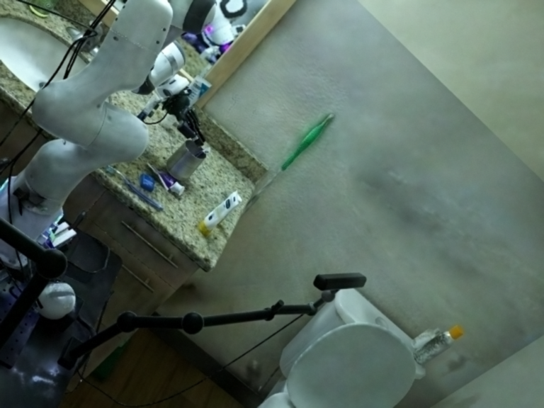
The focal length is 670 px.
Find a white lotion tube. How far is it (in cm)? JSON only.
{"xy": [229, 203], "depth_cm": 192.5}
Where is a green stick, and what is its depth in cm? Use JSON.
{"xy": [302, 145], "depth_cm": 225.5}
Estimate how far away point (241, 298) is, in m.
2.641
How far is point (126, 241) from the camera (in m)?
1.966
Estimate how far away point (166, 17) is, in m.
1.366
